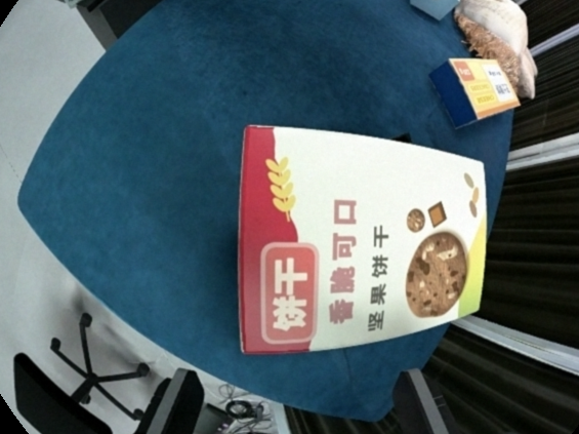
**Please tell me the depth of the beige fringed cloth located at (500, 33) as seen from the camera.
[A] 0.239 meters
[B] 0.498 meters**
A

**What's the depth to the cookie box located at (370, 269)?
[A] 0.103 meters
[B] 0.152 meters**
A

**Estimate the camera's range to the surface at (509, 104).
[A] 0.256 meters
[B] 0.528 meters**
A

**Which sits in front relative to the camera, the surface at (365, 194) or the surface at (455, 94)?
[A] the surface at (455, 94)
[B] the surface at (365, 194)**
B

